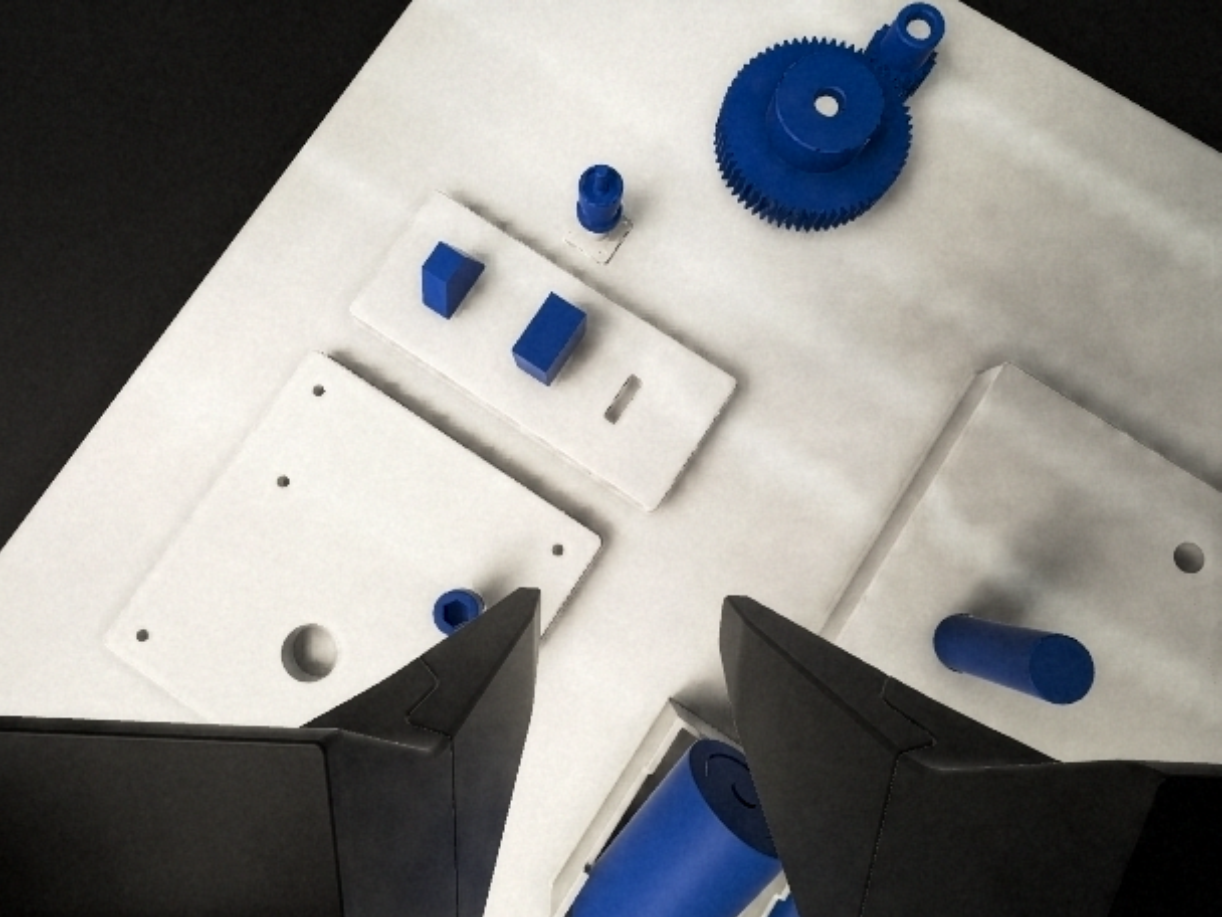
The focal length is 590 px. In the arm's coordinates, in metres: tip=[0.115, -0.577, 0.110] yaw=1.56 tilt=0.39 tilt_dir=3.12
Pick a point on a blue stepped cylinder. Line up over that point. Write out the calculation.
Blue stepped cylinder: at (599, 214)
Where the gripper would land: (608, 585)
Offset right in the picture ≈ -0.007 m
Offset up in the picture ≈ 0.111 m
Picture right, in the arm's axes = (cos(yaw), sin(yaw)) = (cos(1.56), sin(1.56)) = (0.011, 1.000)
Picture up, in the arm's axes = (-sin(yaw), cos(yaw)) = (-1.000, 0.011)
Move = offset right · picture right + offset up · picture up = -0.007 · (0.011, 1.000) + 0.111 · (-1.000, 0.011) = (-0.111, -0.006) m
New position = tip + move = (0.115, -0.577) + (-0.111, -0.006) = (0.004, -0.583) m
Distance to move = √((-0.111)² + (-0.006)²) = 0.111 m
Lined up before moving (within 0.02 m)? 0.111 ≥ 0.02, so no
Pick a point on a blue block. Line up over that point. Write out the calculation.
Blue block: at (451, 288)
Where the gripper would land: (608, 585)
Offset right in the picture ≈ -0.051 m
Offset up in the picture ≈ 0.086 m
Picture right, in the arm's axes = (cos(yaw), sin(yaw)) = (cos(1.56), sin(1.56)) = (0.011, 1.000)
Picture up, in the arm's axes = (-sin(yaw), cos(yaw)) = (-1.000, 0.011)
Move = offset right · picture right + offset up · picture up = -0.051 · (0.011, 1.000) + 0.086 · (-1.000, 0.011) = (-0.087, -0.050) m
New position = tip + move = (0.115, -0.577) + (-0.087, -0.050) = (0.028, -0.627) m
Distance to move = √((-0.087)² + (-0.050)²) = 0.100 m
Lined up before moving (within 0.02 m)? 0.100 ≥ 0.02, so no
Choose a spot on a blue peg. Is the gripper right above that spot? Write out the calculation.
Blue peg: at (999, 650)
Where the gripper would land: (608, 585)
Offset right in the picture ≈ 0.095 m
Offset up in the picture ≈ -0.010 m
Picture right, in the arm's axes = (cos(yaw), sin(yaw)) = (cos(1.56), sin(1.56)) = (0.011, 1.000)
Picture up, in the arm's axes = (-sin(yaw), cos(yaw)) = (-1.000, 0.011)
Move = offset right · picture right + offset up · picture up = 0.095 · (0.011, 1.000) + (-0.010) · (-1.000, 0.011) = (0.011, 0.095) m
New position = tip + move = (0.115, -0.577) + (0.011, 0.095) = (0.126, -0.482) m
Distance to move = √(0.011² + 0.095²) = 0.096 m
Lined up (within 0.02 m)? 0.096 ≥ 0.02, so no
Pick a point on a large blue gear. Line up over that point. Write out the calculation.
Large blue gear: at (796, 188)
Where the gripper would land: (608, 585)
Offset right in the picture ≈ 0.056 m
Offset up in the picture ≈ 0.129 m
Picture right, in the arm's axes = (cos(yaw), sin(yaw)) = (cos(1.56), sin(1.56)) = (0.011, 1.000)
Picture up, in the arm's axes = (-sin(yaw), cos(yaw)) = (-1.000, 0.011)
Move = offset right · picture right + offset up · picture up = 0.056 · (0.011, 1.000) + 0.129 · (-1.000, 0.011) = (-0.128, 0.057) m
New position = tip + move = (0.115, -0.577) + (-0.128, 0.057) = (-0.013, -0.520) m
Distance to move = √((-0.128)² + 0.057²) = 0.140 m
Lined up before moving (within 0.02 m)? 0.140 ≥ 0.02, so no
